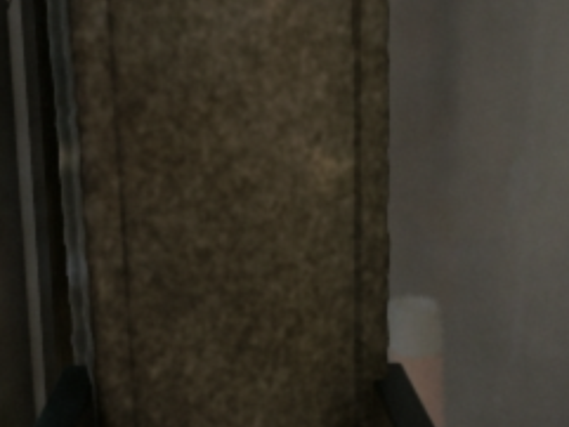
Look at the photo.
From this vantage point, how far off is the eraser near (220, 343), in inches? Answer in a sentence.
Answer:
The depth of the eraser near (220, 343) is 5.4 inches.
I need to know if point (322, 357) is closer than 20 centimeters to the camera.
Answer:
Yes
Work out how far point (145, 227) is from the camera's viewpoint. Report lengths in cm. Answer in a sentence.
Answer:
The estimated depth of point (145, 227) from the camera is 13.1 centimeters.
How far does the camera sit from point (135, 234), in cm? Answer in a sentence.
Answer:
The camera sees point (135, 234) at a depth of 13.1 centimeters.
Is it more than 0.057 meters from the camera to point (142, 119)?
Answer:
Yes
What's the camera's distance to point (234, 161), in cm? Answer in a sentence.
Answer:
The depth of point (234, 161) is 13.4 centimeters.
